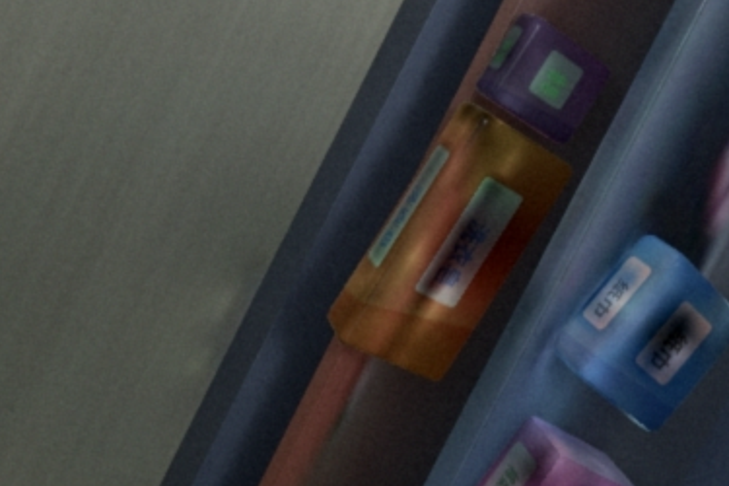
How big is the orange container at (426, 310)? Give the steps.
Actual span ≈ 31.8 cm
Opposite edges: (377, 357), (520, 132)
Span in pixels = √((520 − 377)² + (357 − 132)²) = 267 px
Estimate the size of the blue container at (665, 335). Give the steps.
Actual span ≈ 13.9 cm
Opposite edges: (599, 393), (700, 274)
Span in pixels = √((700 − 599)² + (393 − 274)²) = 156 px
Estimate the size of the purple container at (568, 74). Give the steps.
Actual span ≈ 14.2 cm
Opposite edges: (497, 47), (590, 107)
Span in pixels = √((590 − 497)² + (107 − 47)²) = 111 px
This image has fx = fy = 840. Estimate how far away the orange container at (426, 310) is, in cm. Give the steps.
Distance from the camera = focal length × actual span / span in pixels = 840 × 31.8 / 267 = 100.0 cm
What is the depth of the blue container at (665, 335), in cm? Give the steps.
Distance from the camera = focal length × actual span / span in pixels = 840 × 13.9 / 156 = 74.8 cm
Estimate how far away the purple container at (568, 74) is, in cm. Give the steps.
Distance from the camera = focal length × actual span / span in pixels = 840 × 14.2 / 111 = 107.5 cm
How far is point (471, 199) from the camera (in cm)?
100.1
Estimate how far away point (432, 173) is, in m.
0.999
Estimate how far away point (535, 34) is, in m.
0.999
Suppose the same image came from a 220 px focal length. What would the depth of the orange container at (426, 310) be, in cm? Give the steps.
Distance from the camera = focal length × actual span / span in pixels = 220 × 31.8 / 267 = 26.2 cm
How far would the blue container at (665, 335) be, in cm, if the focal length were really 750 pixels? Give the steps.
Distance from the camera = focal length × actual span / span in pixels = 750 × 13.9 / 156 = 66.8 cm
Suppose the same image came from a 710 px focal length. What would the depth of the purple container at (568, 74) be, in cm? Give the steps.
Distance from the camera = focal length × actual span / span in pixels = 710 × 14.2 / 111 = 90.8 cm
